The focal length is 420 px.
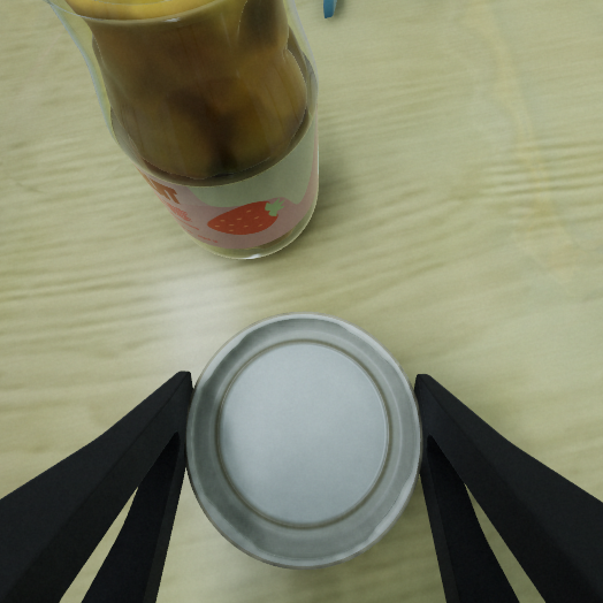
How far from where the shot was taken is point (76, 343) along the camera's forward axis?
0.567 feet

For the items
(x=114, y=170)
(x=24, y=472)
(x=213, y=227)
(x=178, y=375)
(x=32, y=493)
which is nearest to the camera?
(x=32, y=493)

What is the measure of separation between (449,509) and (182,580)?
0.102m

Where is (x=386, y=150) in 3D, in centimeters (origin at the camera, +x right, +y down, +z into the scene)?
(3.9, -7.0, 18.9)

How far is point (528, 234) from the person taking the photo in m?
0.176

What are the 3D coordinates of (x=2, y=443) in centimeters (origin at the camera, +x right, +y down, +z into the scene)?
(-11.2, 5.2, 16.4)

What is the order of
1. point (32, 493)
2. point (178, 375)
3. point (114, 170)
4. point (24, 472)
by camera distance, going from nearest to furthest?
point (32, 493) → point (178, 375) → point (24, 472) → point (114, 170)

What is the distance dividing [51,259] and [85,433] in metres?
0.075

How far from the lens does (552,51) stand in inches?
7.84

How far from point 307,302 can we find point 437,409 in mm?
86

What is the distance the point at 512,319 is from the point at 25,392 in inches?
7.56

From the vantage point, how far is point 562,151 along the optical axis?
0.185 metres

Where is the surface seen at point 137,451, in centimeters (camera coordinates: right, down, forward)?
(-3.0, 2.7, 7.9)

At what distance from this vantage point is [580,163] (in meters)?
0.183

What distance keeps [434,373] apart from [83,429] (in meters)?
0.134

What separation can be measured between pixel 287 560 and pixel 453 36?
0.234 meters

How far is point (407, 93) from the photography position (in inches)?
7.74

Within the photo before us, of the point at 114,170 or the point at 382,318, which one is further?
the point at 114,170

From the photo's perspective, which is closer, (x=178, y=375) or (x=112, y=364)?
(x=178, y=375)

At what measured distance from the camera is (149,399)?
0.094m

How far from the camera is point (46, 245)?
7.27 inches

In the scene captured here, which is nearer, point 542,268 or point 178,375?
point 178,375

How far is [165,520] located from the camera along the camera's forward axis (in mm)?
97
